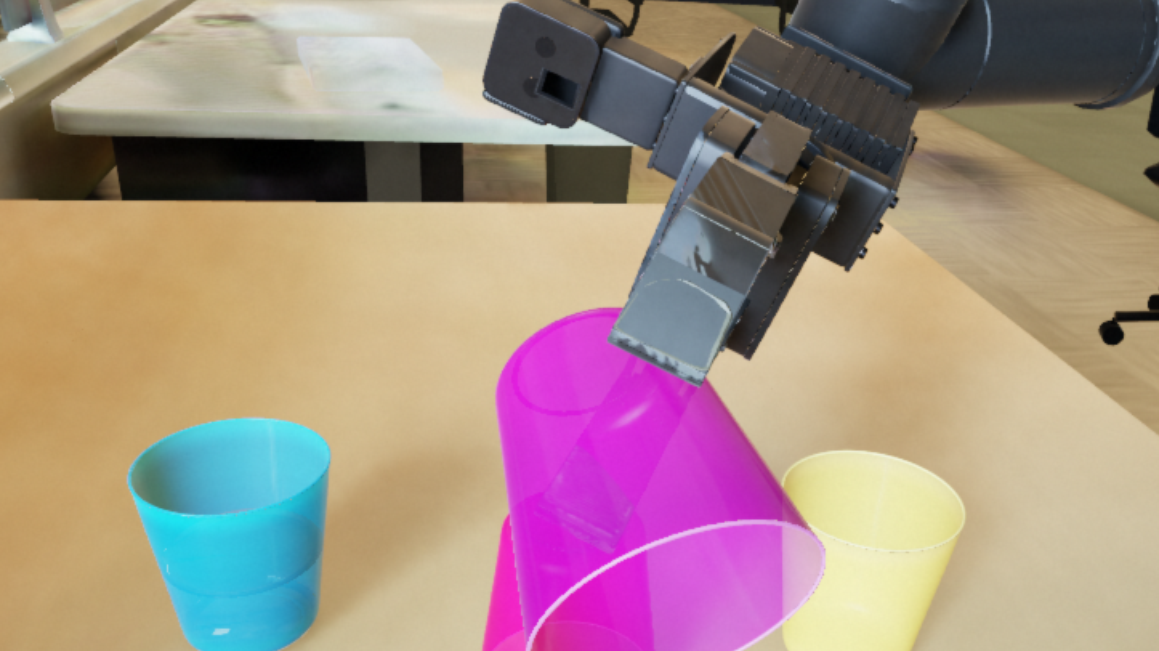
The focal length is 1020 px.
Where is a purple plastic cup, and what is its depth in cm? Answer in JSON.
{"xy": [710, 542], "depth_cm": 29.6}
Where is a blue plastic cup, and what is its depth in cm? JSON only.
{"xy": [266, 534], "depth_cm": 40.3}
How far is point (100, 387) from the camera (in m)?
0.646
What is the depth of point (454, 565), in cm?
50.9
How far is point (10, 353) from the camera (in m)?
0.678
